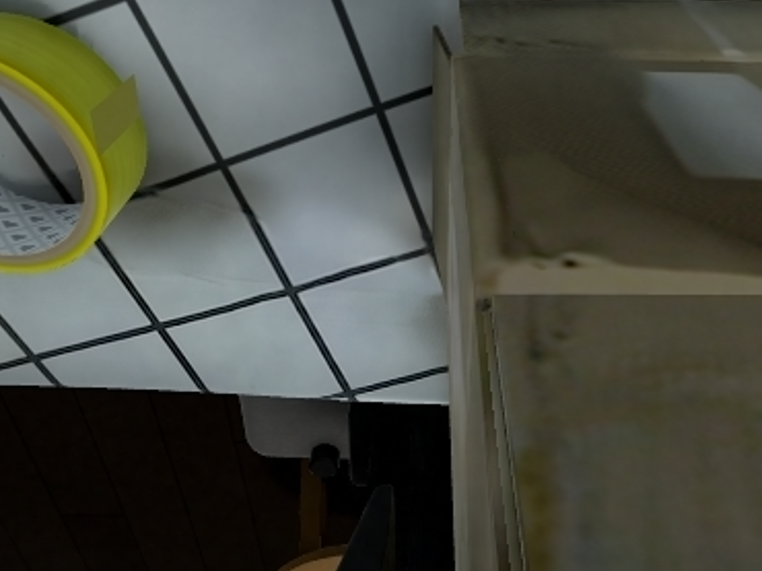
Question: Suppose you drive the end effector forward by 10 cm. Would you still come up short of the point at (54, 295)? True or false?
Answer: true

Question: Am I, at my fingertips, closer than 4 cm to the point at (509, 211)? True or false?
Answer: false

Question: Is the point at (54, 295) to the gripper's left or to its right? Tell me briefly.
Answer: To center on the point at (54, 295), the arm must translate left.

